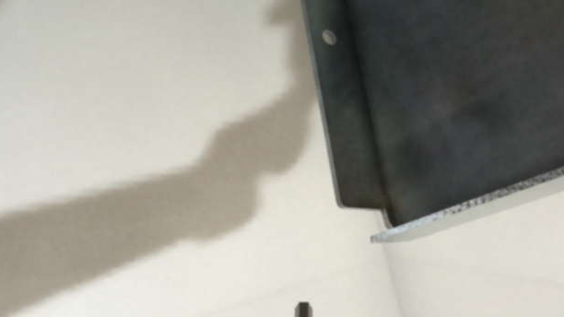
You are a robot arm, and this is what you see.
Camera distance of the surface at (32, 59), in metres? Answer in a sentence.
The distance from the camera to the surface at (32, 59) is 0.788 m.
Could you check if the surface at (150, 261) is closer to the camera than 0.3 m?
no
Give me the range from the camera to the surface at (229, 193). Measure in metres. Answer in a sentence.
The camera sees the surface at (229, 193) at a depth of 0.863 m.
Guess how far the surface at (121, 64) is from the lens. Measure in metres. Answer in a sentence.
By my estimate, the surface at (121, 64) is 0.848 m from the camera.
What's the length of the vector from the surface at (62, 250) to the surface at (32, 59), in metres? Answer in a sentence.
The surface at (32, 59) lies at a distance from the surface at (62, 250) of about 0.244 m.
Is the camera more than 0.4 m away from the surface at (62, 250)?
yes
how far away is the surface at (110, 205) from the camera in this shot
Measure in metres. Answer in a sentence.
The camera sees the surface at (110, 205) at a depth of 0.773 m.
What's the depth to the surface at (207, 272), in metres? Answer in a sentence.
The z-distance from the camera to the surface at (207, 272) is 0.807 m.
